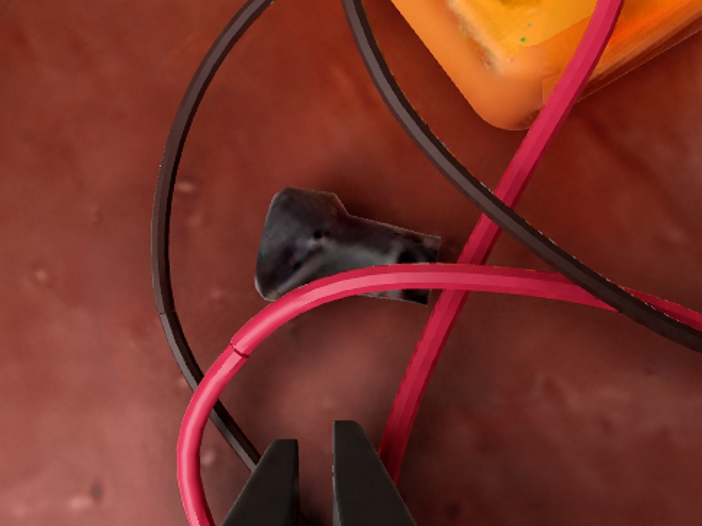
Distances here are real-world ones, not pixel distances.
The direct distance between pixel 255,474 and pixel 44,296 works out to 2.3 in.
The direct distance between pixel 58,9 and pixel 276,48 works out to 1.5 in.
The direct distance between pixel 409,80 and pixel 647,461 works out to 2.6 in.
